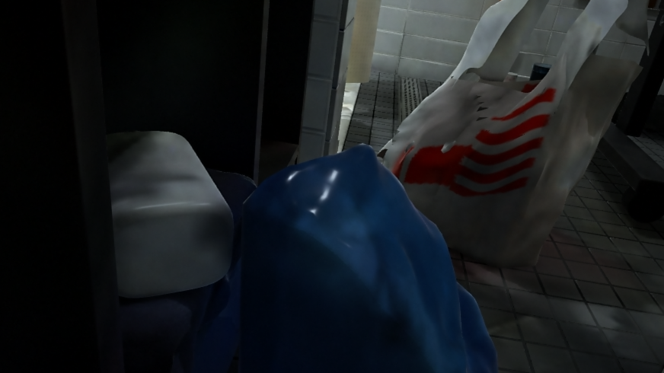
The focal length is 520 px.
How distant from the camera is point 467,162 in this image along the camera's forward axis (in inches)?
27.01

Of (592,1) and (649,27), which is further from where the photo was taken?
(649,27)

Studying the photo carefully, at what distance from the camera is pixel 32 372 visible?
8.56 inches

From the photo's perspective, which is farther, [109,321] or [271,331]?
[271,331]

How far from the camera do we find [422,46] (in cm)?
169.3

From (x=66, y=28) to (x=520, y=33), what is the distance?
2.344 ft

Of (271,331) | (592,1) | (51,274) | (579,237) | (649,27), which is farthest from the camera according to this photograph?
(649,27)

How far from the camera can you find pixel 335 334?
0.277 m

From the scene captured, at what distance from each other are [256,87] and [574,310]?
488mm

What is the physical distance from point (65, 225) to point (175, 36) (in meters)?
0.254

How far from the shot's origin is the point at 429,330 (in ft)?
0.891

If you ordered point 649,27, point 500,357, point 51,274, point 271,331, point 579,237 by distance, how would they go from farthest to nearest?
point 649,27 > point 579,237 > point 500,357 > point 271,331 > point 51,274

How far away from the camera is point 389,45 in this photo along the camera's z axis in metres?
1.704

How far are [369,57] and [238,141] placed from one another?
886 mm

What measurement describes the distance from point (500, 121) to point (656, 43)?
1.847 feet

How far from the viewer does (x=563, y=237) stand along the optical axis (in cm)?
81.4

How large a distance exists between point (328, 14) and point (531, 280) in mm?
438

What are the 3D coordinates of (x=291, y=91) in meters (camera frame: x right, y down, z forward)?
(-0.052, -0.122, 0.665)

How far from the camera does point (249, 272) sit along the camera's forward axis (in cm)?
28.9

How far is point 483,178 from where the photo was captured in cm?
67.6

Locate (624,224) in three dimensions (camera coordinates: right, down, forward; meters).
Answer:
(0.506, 0.067, 0.888)

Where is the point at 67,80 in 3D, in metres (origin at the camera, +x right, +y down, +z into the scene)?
(-0.082, -0.033, 0.160)

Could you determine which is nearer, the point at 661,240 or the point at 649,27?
the point at 661,240
